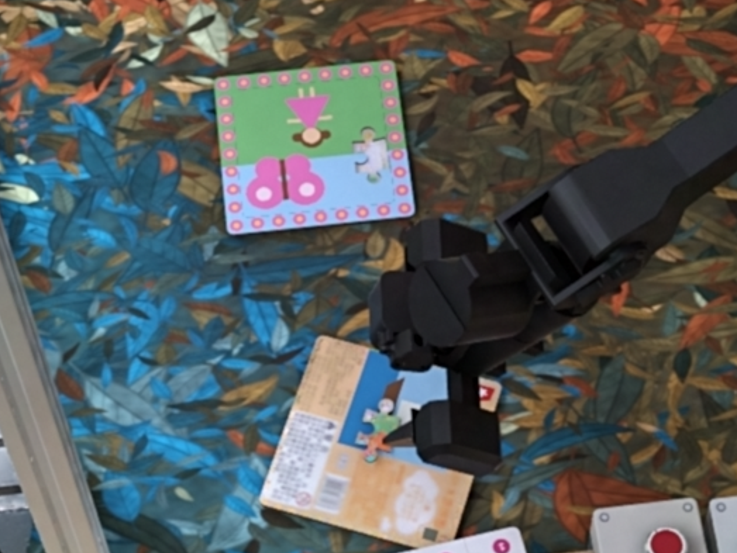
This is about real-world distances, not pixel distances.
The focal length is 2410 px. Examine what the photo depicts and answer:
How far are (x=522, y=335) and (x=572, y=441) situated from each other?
0.640 feet

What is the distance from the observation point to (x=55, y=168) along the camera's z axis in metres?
1.93

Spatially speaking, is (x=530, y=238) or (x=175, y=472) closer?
(x=530, y=238)

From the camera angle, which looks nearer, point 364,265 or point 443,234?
point 443,234

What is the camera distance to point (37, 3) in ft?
6.57

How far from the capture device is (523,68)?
1964mm

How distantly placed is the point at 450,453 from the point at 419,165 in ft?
1.14

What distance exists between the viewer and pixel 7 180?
1921 mm

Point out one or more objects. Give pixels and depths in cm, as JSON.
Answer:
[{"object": "girl puzzle board", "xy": [336, 175], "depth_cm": 191.2}, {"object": "grey red button box", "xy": [627, 548], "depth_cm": 168.8}]

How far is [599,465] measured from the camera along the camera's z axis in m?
1.79

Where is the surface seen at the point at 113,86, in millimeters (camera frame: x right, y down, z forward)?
(-208, -155, 1963)

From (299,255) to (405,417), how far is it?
0.542ft

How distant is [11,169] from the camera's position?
1926mm

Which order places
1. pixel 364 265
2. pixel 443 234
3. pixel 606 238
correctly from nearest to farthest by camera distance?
pixel 606 238
pixel 443 234
pixel 364 265

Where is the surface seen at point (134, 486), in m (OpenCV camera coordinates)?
(-0.174, 0.156, 1.791)

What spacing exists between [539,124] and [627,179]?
0.37m

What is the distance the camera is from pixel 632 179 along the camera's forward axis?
1570 millimetres

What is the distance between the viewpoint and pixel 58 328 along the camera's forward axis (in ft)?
6.09
